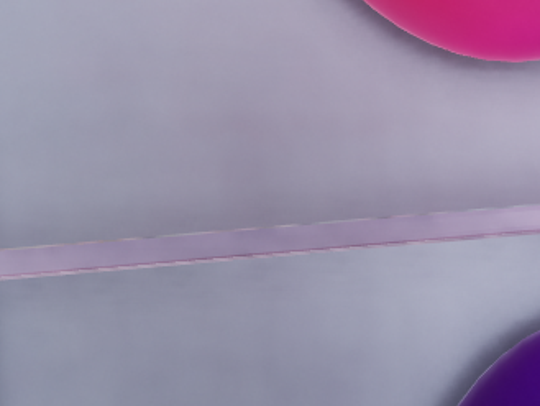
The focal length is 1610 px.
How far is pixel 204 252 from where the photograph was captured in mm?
117

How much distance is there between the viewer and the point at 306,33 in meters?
0.185

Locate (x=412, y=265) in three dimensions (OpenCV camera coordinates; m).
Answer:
(0.016, 0.007, 0.185)

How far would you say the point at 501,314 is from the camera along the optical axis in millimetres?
184

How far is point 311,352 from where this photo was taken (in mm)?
186

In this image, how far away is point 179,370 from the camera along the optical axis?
187 millimetres

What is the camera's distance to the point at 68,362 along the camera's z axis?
7.38 inches

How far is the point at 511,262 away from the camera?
184 mm

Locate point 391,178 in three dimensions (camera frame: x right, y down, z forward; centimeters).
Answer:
(1.4, -0.3, 18.5)

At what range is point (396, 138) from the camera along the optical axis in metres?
0.185

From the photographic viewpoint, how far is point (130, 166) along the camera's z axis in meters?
0.187
